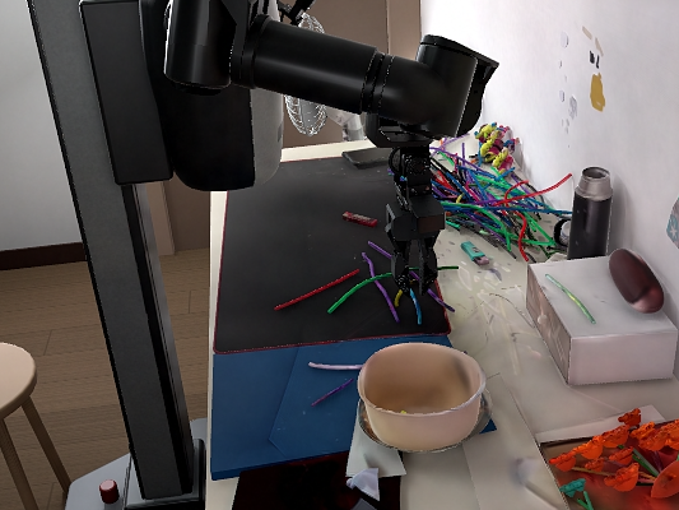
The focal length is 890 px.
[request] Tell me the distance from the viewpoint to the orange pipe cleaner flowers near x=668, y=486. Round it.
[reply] 4 feet
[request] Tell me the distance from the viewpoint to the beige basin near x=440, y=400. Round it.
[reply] 4 feet
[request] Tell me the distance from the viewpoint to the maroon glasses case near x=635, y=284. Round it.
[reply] 4 feet
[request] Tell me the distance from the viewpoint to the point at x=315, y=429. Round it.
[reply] 4 feet
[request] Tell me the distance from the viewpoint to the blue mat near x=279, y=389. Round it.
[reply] 5 feet
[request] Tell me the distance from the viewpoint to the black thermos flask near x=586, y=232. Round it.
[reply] 5 feet
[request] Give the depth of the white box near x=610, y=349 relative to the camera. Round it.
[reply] 4 feet
